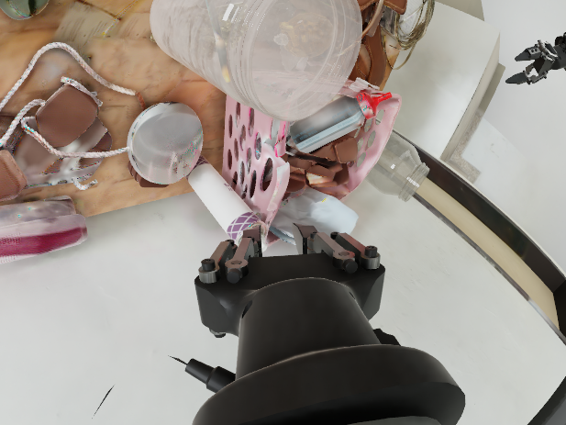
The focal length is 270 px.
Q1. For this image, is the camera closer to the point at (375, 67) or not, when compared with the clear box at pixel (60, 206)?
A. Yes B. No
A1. B

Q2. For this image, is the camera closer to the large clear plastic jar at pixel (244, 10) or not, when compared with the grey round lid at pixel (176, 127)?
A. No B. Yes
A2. B

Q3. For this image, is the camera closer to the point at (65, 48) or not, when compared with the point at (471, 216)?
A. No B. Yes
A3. B

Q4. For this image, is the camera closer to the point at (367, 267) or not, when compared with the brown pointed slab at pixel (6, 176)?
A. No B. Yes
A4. B

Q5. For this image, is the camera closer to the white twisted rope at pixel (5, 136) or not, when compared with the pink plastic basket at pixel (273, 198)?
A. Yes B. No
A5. A

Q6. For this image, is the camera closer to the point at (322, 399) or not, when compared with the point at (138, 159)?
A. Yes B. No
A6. A

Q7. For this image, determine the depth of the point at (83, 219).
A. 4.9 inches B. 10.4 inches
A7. B

